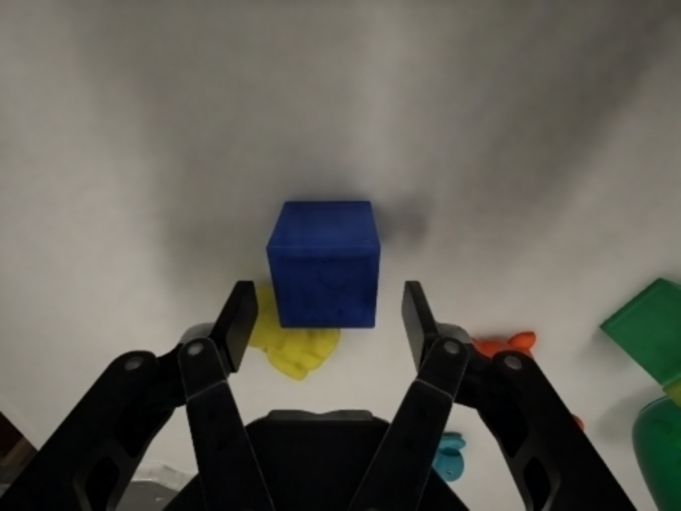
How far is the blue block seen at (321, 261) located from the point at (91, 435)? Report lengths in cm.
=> 9.4 centimeters.
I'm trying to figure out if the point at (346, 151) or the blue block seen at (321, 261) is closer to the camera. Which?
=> The blue block seen at (321, 261).
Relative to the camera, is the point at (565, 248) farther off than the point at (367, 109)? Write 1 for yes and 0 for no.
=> 1
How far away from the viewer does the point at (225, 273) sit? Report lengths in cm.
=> 20.7 centimeters.
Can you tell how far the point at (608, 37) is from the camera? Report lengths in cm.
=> 13.4 centimeters.
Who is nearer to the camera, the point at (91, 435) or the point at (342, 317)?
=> The point at (91, 435).
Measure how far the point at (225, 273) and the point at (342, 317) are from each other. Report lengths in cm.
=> 9.9 centimeters.
